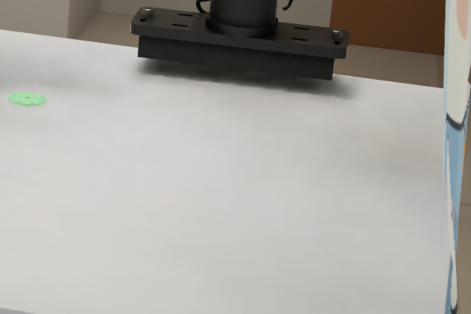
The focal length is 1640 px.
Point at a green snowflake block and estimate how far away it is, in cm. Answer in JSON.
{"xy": [37, 98], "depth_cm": 142.0}
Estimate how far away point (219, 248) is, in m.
1.136
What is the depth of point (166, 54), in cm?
151.2
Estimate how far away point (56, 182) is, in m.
1.233
